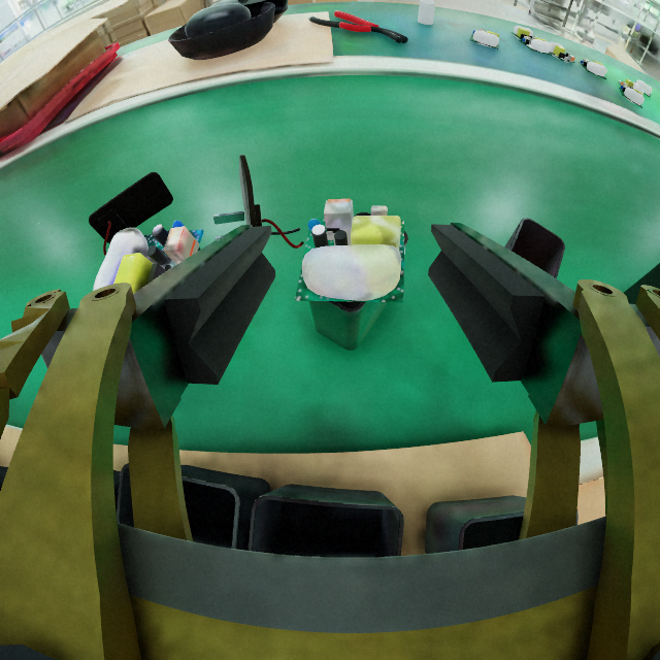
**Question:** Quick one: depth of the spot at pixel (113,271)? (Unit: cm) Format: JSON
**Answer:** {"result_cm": 13.7}

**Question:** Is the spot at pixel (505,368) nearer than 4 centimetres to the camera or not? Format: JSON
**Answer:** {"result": false}

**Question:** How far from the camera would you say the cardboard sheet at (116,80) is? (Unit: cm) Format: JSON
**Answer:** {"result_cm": 36.5}

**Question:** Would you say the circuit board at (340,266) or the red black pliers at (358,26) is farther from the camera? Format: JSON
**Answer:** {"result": "red black pliers"}

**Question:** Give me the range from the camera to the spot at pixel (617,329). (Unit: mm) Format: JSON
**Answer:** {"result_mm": 32}

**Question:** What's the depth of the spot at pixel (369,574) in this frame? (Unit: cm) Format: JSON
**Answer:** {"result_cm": 1.7}

